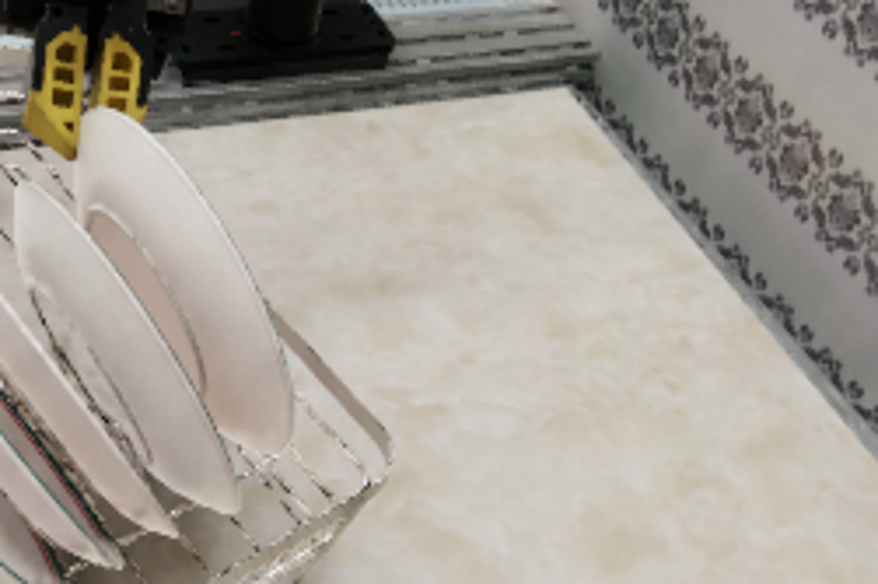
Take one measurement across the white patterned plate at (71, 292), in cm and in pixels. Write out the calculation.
Real span ≈ 18.7 cm
Opposite edges: (14, 199), (223, 513)
Apparent span = √((223 - 14)² + (513 - 199)²) = 377 px
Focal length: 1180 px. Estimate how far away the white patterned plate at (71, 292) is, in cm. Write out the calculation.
Depth = focal length · real span / apparent span = 1180 · 18.7 / 377 = 58.5 cm
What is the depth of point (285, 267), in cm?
83.4
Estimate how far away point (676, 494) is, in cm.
74.9
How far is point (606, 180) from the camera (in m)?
0.979
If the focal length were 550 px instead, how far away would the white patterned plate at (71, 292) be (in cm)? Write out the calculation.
Depth = focal length · real span / apparent span = 550 · 18.7 / 377 = 27.3 cm
